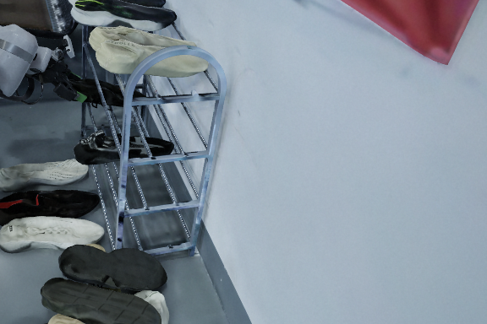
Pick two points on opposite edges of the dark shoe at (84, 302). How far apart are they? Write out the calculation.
Physical size ~ 26.2 cm
Edge pixels: (41, 295), (161, 317)
Size in the image = sqrt((161 - 41)**2 + (317 - 295)**2) = 122 px
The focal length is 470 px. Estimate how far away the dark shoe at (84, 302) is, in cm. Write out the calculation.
Distance from the camera = focal length * physical size / size in the image = 470 * 26.2 / 122 = 100.9 cm
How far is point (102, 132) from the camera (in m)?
1.245
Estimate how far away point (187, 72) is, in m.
1.047
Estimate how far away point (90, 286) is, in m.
1.081
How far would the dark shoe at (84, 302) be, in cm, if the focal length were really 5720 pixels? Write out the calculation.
Distance from the camera = focal length * physical size / size in the image = 5720 * 26.2 / 122 = 1228.4 cm
